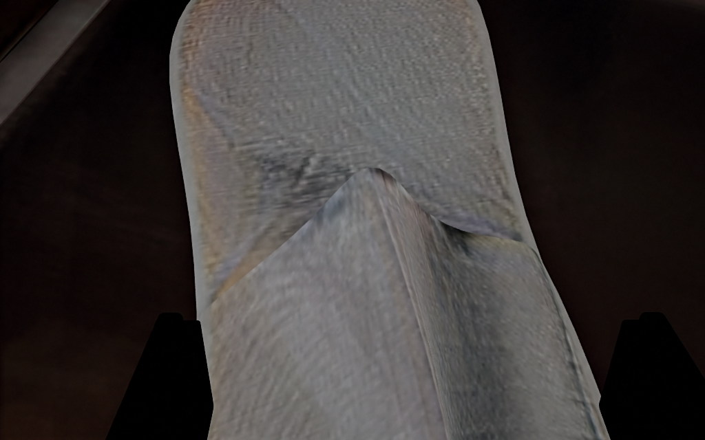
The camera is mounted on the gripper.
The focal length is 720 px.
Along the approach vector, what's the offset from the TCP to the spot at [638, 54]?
Approx. 17.9 cm.
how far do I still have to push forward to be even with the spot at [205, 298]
Approx. 6.4 cm.
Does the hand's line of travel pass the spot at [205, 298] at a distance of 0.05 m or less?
No.
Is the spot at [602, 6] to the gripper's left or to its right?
Right.
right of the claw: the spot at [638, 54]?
Yes.
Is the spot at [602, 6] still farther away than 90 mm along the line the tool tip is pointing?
Yes.
